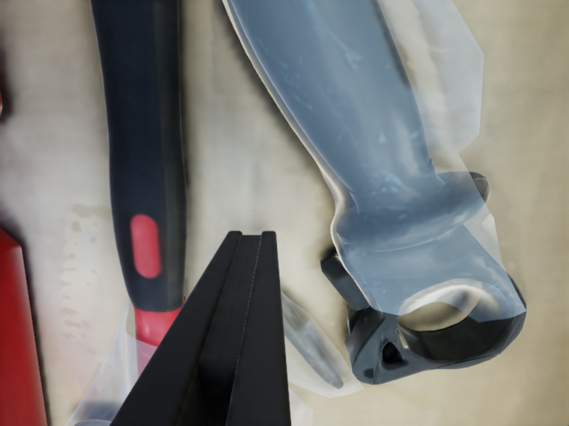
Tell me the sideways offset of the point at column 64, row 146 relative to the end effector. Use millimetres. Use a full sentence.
The side-to-side move that centers the gripper on the point at column 64, row 146 is 69 millimeters left.
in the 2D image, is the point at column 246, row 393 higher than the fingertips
No.
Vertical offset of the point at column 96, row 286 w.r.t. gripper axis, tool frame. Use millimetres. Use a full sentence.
The up/down move of the end effector in its own frame that lines it up with the point at column 96, row 286 is 25 millimeters down.
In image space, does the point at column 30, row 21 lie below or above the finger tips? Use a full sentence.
In the camera image, the point at column 30, row 21 is above the finger tips.
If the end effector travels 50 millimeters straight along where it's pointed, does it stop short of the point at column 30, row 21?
No.
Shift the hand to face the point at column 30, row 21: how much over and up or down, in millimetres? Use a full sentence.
Lining up the fingers on the point at column 30, row 21 means moving them 69 millimeters left and 70 millimeters up.
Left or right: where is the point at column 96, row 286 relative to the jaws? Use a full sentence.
With the gripper as reference, the point at column 96, row 286 sits to the left.
